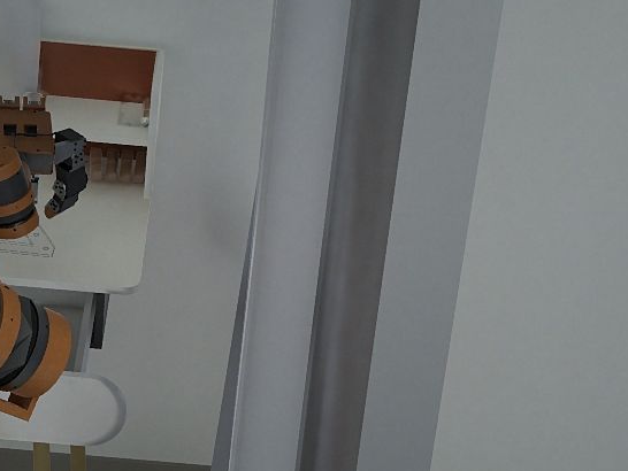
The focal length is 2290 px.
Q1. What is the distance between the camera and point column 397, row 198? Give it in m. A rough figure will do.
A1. Its depth is about 2.3 metres.

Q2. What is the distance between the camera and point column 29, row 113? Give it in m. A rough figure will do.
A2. Its depth is about 3.2 metres.

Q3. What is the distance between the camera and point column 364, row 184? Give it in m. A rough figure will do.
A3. Its depth is about 2.8 metres.

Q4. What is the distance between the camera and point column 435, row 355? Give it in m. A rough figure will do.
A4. Its depth is about 2.4 metres.

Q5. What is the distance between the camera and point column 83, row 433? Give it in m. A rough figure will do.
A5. Its depth is about 3.2 metres.

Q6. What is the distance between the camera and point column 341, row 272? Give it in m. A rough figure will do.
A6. Its depth is about 3.2 metres.

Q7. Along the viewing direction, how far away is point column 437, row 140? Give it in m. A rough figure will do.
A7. It's about 2.3 metres away.

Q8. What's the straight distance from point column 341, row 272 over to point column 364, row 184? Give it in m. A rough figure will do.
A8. Looks like 0.4 metres.

